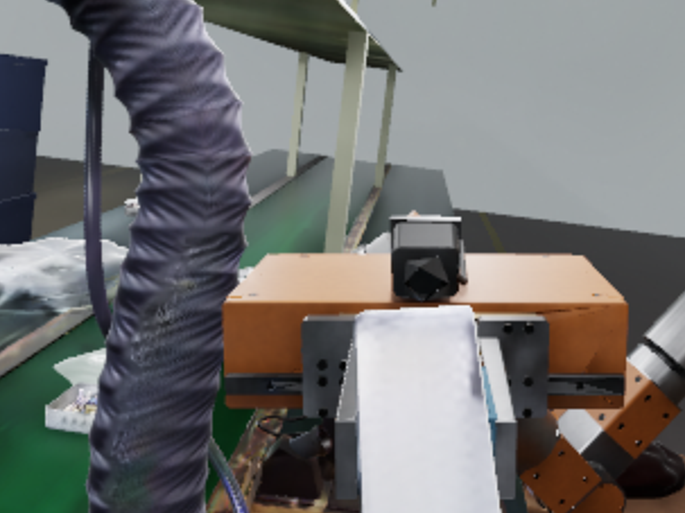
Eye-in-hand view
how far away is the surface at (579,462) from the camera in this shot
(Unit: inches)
23.7
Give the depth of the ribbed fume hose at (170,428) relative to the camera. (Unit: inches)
18.4
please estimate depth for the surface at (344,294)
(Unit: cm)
30.8
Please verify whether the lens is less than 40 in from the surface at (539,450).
Yes.
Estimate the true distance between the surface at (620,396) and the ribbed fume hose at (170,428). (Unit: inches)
10.8
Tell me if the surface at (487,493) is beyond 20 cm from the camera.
No.
